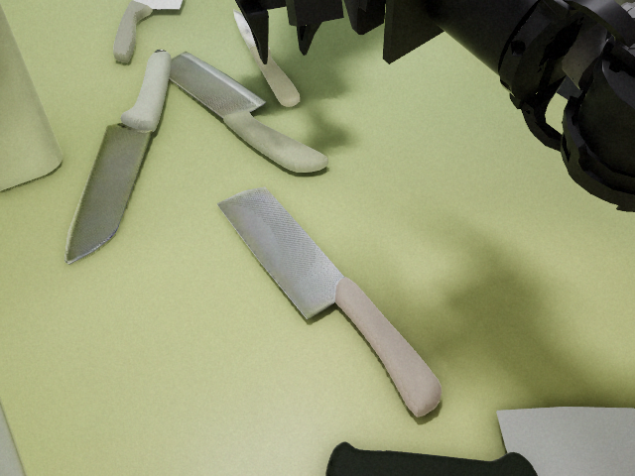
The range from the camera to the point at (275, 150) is 600 millimetres.
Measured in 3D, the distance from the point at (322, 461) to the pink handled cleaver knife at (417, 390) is 81 millimetres.
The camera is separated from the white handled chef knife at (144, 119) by 625 millimetres.
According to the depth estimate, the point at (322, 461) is 413 millimetres from the camera.
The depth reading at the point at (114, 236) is 548 millimetres.
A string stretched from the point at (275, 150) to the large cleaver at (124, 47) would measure 265 millimetres.
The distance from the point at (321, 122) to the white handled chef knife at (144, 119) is 184 millimetres.
